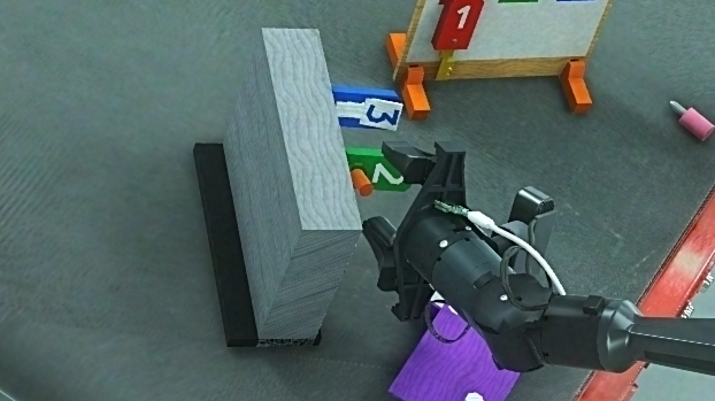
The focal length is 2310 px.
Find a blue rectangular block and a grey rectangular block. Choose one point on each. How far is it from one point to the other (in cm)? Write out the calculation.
Blue rectangular block: at (363, 103), depth ≈ 205.8 cm
Grey rectangular block: at (253, 194), depth ≈ 203.8 cm
Offset across the image ≈ 12.7 cm
Depth offset = 205.8 - 203.8 = 2.0 cm
Straight-line distance = sqrt(offset across the image^2 + depth offset^2) = sqrt(12.7^2 + 2.0^2) = 12.9 cm
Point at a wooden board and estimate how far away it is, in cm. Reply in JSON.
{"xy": [577, 17], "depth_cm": 224.4}
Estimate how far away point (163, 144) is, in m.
2.142
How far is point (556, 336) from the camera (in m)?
1.773
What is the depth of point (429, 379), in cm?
201.4
